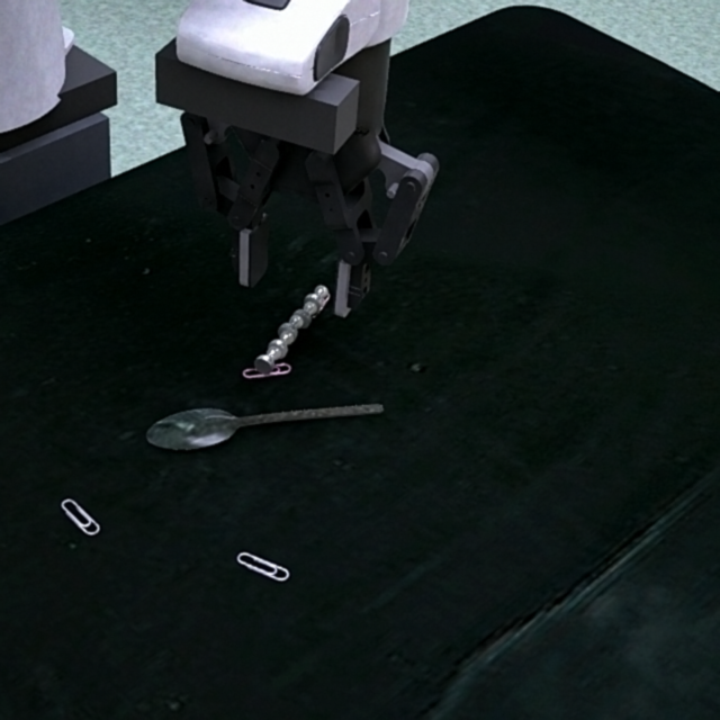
The distance between the camera and the bulging rod at x=322, y=293 comes out to 877 millimetres.
The distance between the camera and the spoon at x=185, y=428 comes out to 786 millimetres.
The distance between the camera and the surface at x=451, y=189 comes out to 991 millimetres.
The distance between the camera and the surface at x=296, y=56 comes out to 637 millimetres.
The distance between the camera and the surface at x=510, y=95 comes out to 1091 millimetres.
The distance between the camera and the surface at x=612, y=646 comes out to 707 millimetres.
